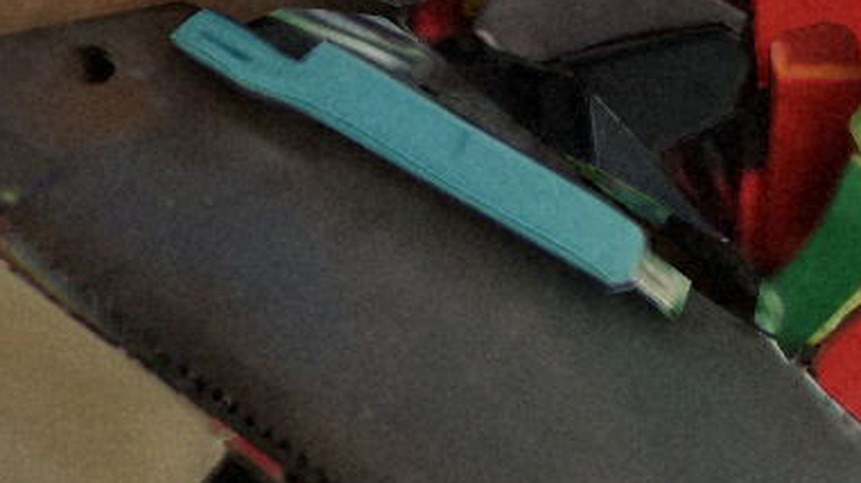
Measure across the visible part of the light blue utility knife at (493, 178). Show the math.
Physical span ≈ 13.8 cm
Edges: (194, 14), (689, 286)
Span in the image = sqrt((689 - 194)^2 + (286 - 14)^2) = 565 px
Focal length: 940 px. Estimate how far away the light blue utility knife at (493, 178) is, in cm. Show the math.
Depth = focal length * physical span / span in the image = 940 * 13.8 / 565 = 23.0 cm
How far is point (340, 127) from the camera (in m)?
0.232
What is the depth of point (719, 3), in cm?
25.8
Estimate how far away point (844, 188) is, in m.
0.236
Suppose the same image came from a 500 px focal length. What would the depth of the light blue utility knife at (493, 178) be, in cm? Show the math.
Depth = focal length * physical span / span in the image = 500 * 13.8 / 565 = 12.2 cm
